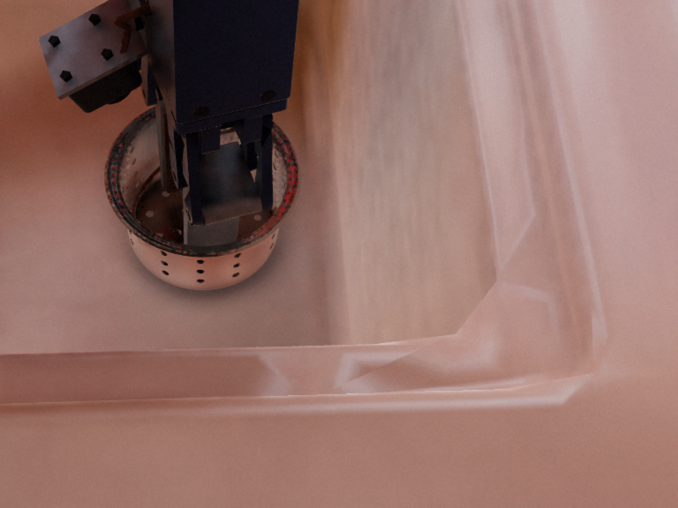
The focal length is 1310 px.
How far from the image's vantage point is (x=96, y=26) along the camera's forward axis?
0.45 m

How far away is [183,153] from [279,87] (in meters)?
0.05

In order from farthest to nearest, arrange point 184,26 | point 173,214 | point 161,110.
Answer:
point 173,214, point 161,110, point 184,26

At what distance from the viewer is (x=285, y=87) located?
43.6 centimetres

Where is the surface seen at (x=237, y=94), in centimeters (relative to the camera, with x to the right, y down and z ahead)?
(-3.3, -5.2, 43.0)

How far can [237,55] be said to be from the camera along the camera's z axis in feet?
1.35

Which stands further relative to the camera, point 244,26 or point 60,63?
point 60,63

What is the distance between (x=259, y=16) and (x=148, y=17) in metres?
0.04

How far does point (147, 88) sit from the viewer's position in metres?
0.50

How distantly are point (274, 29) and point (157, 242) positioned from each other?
13.2cm

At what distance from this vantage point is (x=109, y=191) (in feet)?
1.71

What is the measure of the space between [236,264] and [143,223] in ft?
0.15

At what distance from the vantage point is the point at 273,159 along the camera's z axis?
55.2 cm

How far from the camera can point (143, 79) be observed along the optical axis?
504 millimetres

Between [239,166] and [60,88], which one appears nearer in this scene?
[60,88]

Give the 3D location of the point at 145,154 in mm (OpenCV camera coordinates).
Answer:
(-82, -42, 554)

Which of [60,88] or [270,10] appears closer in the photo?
[270,10]

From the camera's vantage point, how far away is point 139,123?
54.1 cm

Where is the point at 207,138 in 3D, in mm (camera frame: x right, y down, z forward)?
(-45, -40, 447)

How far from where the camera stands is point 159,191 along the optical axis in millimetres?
573

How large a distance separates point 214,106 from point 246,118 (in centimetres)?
1.6

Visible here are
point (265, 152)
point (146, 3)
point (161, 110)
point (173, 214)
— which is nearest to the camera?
point (146, 3)

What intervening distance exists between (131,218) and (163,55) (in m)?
0.11
